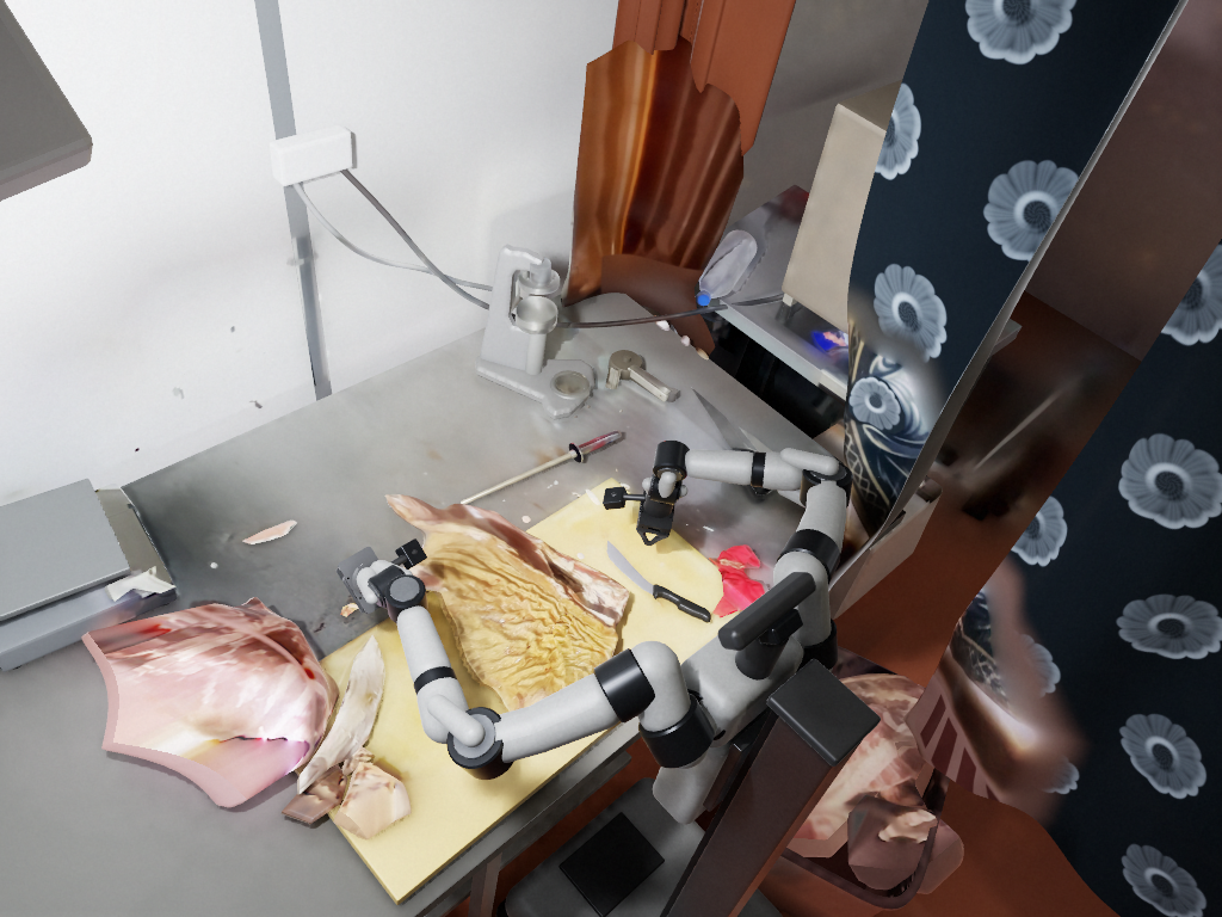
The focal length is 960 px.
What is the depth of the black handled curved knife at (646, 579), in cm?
201.4
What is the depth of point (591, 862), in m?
2.182
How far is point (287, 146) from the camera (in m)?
1.869
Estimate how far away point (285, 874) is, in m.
1.517
